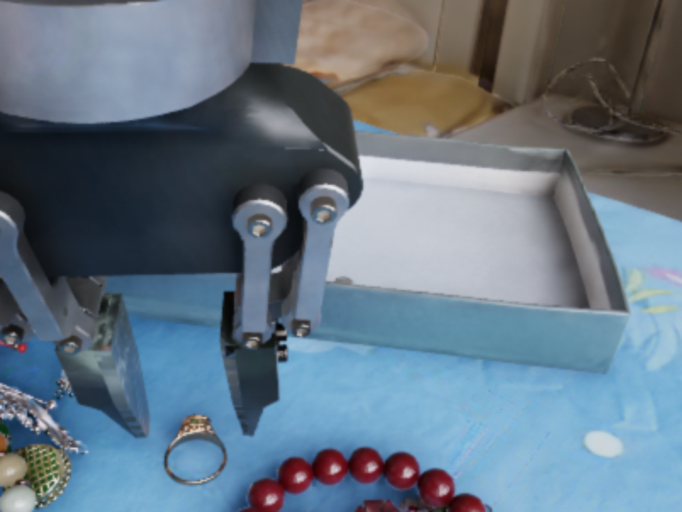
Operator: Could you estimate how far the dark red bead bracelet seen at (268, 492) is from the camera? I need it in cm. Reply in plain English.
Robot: 20.1 cm from the camera.
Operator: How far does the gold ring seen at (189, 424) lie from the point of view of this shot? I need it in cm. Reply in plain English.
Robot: Around 23.1 cm.
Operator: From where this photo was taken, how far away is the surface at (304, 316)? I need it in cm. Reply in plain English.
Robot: That's 14.7 cm.
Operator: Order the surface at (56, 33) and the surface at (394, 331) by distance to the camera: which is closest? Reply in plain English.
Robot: The surface at (56, 33), it seems.
